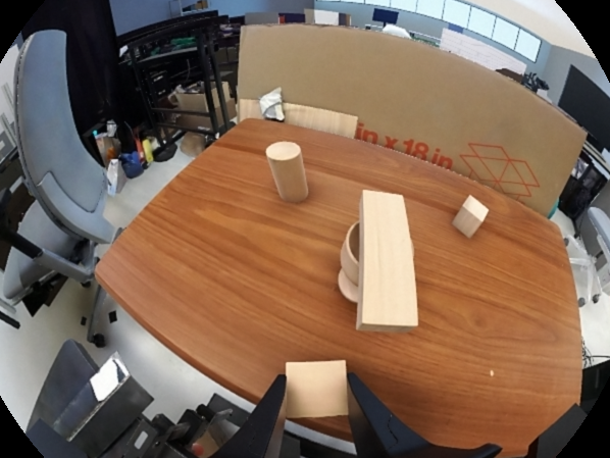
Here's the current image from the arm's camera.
**I need to center on the wooden rectangular block @ (398, 302). Shift left or right? Answer in JSON.**
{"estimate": "right"}

**how much further does the gripper need to advance to be level with the wooden cube @ (470, 210)
I need it in inches. Answer in JSON.**
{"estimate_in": 4.7}

**I'm aiming for the wooden cylinder: left or right from here? Answer in JSON.**
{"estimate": "left"}

**Where does the wooden cube @ (470, 210) sit laterally compared with the fingertips, in inches? Answer in JSON. Use signs: + is right.**
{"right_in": 6.8}

